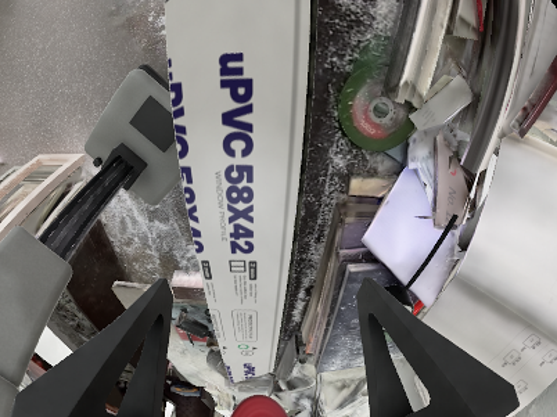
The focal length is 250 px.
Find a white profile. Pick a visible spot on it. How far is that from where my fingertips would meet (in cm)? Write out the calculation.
Where the fingertips would meet: pixel (266, 289), depth ≈ 10.4 cm
White profile: pixel (259, 166), depth ≈ 11.2 cm
Ahead = object depth - fingertip depth = 11.2 - 10.4 = 0.8 cm
Right of the fingertips ≈ -0.3 cm
Down from the fingertips ≈ -5.3 cm
Straight-line distance = sqrt(ahead^2 + right^2 + down^2) = sqrt(0.8^2 + (-0.3)^2 + (-5.3)^2) = 5.4 cm
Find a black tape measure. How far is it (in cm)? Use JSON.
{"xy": [398, 290], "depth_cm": 24.6}
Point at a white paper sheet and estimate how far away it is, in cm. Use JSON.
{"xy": [392, 236], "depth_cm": 23.0}
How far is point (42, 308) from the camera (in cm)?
32.4
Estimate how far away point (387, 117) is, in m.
0.206
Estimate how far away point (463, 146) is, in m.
0.205
